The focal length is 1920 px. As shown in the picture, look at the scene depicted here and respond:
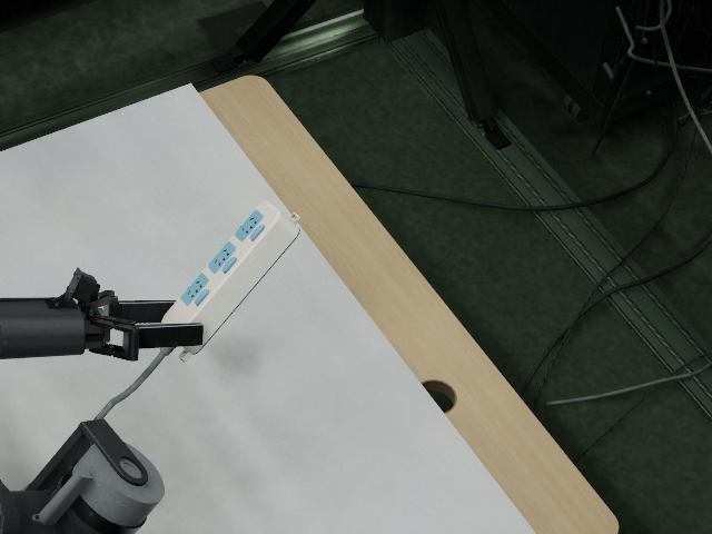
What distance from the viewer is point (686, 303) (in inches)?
120.44

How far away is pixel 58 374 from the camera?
2.084 m

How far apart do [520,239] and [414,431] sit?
1.098m

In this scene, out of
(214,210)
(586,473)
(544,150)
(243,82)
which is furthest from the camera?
(544,150)

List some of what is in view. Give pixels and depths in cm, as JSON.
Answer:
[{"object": "white power strip", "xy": [243, 260], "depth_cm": 185.9}]

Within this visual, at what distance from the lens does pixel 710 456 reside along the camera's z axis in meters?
2.864

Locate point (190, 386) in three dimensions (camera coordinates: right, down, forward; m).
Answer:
(-0.180, 0.130, 2.085)

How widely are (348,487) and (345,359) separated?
0.170 m

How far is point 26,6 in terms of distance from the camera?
334.2 cm

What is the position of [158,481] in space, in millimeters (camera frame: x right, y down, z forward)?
(-167, 182, 1626)

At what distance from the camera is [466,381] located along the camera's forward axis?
2.143 metres

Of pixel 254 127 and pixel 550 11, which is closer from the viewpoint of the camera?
pixel 254 127

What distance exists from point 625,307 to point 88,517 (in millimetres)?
1578

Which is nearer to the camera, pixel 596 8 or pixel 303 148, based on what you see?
pixel 303 148

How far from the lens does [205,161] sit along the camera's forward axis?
90.84 inches

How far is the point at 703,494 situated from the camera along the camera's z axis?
281.8cm

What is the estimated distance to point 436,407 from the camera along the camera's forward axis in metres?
2.090

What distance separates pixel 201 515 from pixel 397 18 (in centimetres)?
155.2
